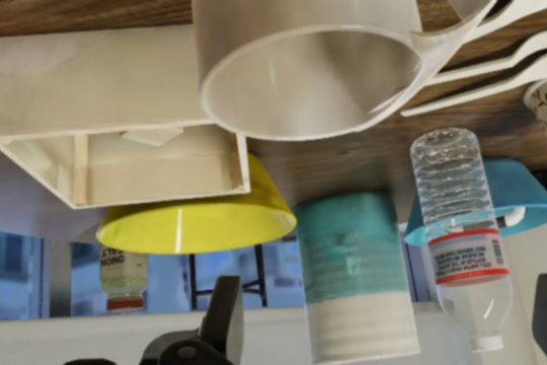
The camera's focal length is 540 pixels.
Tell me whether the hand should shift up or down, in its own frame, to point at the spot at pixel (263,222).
Down
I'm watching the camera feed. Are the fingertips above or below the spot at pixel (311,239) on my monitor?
Below
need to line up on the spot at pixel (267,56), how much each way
Left 0.038 m, up 0.065 m
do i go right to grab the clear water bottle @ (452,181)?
Yes
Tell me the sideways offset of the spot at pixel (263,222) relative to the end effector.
Left 0.056 m
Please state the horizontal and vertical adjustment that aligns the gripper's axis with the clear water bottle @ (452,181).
Right 0.113 m, down 0.054 m
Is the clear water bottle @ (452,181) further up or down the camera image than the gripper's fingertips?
Up
